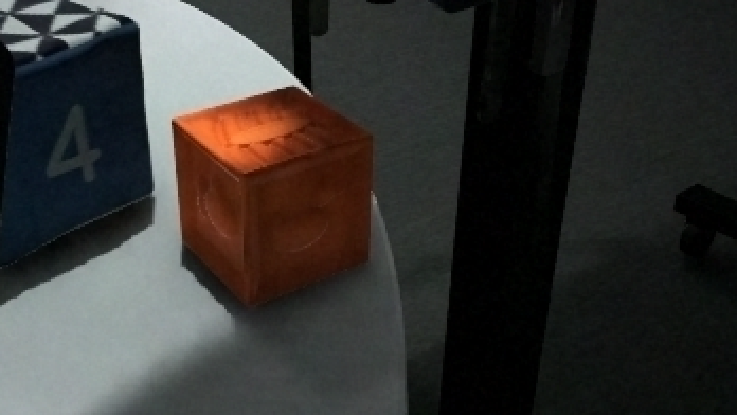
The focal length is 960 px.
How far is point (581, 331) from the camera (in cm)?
150.4
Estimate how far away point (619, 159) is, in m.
1.987
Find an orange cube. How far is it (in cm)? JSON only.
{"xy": [267, 206], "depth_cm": 33.0}
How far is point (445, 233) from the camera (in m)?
1.754
